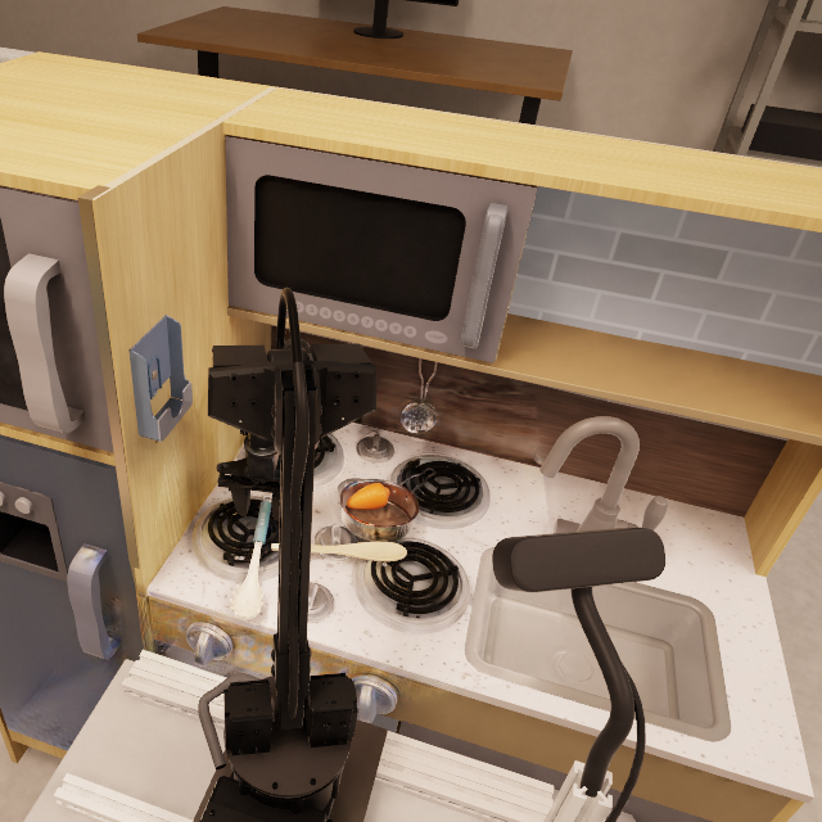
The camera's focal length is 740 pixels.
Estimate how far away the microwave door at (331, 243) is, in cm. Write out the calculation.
Actual size ≈ 30.9 cm
Edge pixels: (227, 226), (516, 274)
Size in the image = √((516 - 227)² + (274 - 226)²) = 293 px
Distance from the camera = focal length × actual size / size in the image = 740 × 30.9 / 293 = 78.0 cm
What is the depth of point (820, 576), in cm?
172.8
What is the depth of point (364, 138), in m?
0.72
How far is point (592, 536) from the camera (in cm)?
38.4
